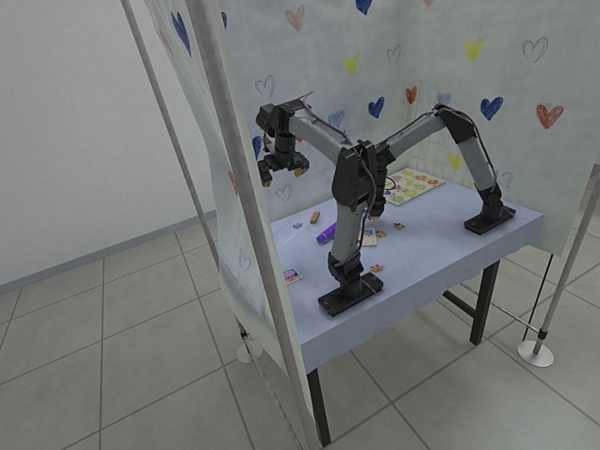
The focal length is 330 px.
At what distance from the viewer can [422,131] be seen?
1.050 meters

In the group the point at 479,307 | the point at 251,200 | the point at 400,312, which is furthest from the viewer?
the point at 479,307

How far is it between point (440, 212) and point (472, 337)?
0.723m

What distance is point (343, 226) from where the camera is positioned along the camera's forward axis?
32.32 inches

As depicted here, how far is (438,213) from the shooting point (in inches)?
51.28

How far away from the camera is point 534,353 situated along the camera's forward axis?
1521 mm

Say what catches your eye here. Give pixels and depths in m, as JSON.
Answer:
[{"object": "fruit puzzle board", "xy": [399, 173], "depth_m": 1.637}]

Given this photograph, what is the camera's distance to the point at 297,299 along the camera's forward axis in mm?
1021

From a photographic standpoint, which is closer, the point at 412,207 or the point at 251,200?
the point at 251,200

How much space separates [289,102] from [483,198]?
2.482ft

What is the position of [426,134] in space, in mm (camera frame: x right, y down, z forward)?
(406, -290, 1053)

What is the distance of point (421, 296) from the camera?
3.428ft

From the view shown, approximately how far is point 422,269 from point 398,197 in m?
0.472

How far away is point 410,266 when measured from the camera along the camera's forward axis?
107.0 centimetres

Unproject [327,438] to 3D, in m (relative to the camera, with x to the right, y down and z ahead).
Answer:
(0.108, 0.849, 1.308)

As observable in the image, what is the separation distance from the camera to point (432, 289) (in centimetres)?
105.6

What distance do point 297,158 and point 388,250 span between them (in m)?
0.468

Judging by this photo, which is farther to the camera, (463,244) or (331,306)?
(463,244)
